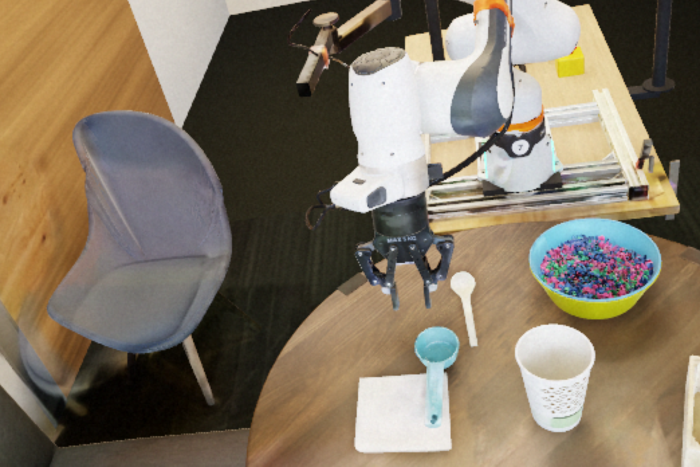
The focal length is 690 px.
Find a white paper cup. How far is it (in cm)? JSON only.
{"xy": [555, 405], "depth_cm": 81.3}
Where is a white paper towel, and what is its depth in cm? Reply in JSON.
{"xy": [400, 430], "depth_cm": 90.2}
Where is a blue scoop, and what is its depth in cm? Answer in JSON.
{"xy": [439, 341], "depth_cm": 99.6}
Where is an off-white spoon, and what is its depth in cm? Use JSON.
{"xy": [460, 281], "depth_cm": 109.1}
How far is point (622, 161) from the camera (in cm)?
153.2
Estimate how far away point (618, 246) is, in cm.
102.8
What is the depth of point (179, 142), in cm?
238.0
